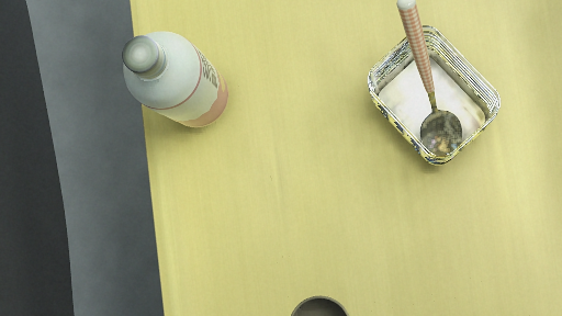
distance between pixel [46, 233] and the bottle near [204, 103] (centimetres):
83.9
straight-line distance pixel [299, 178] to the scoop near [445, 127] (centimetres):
14.4
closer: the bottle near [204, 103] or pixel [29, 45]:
bottle near [204, 103]
